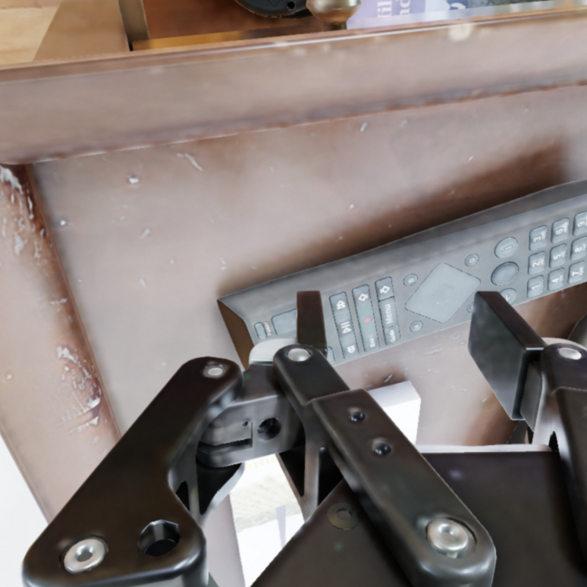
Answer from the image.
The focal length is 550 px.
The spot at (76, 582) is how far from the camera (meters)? Roughly 0.073 m.
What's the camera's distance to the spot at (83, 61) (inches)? It's about 5.2 in away.
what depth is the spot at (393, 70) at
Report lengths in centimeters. The depth is 15.7 cm.
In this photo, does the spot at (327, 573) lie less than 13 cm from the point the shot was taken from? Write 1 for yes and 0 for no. 1
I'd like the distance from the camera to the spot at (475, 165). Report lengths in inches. Estimated at 8.5 in.
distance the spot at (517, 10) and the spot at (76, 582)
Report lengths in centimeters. That's roughly 33.7 cm.
